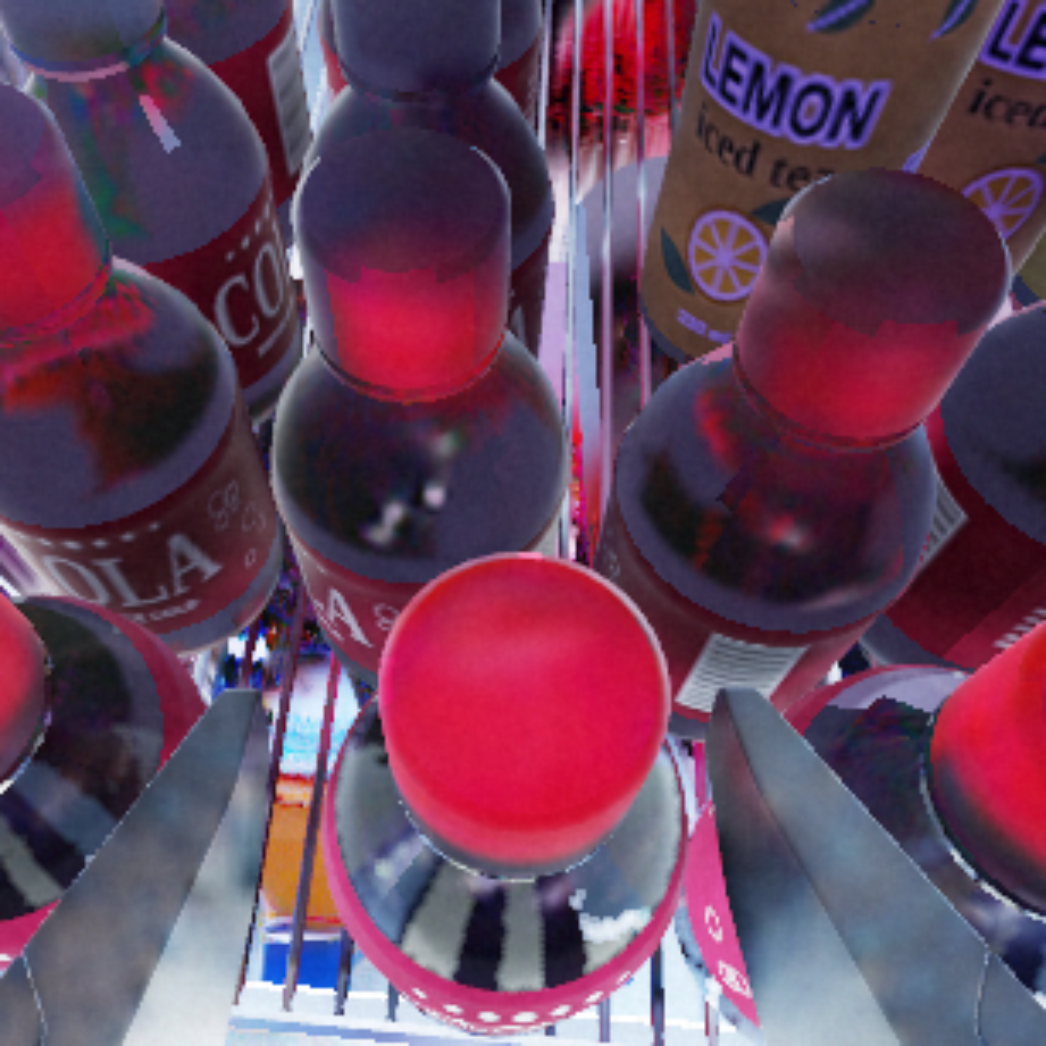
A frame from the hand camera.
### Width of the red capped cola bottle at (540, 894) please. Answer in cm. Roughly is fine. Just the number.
5

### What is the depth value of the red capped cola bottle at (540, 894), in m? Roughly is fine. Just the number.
0.12

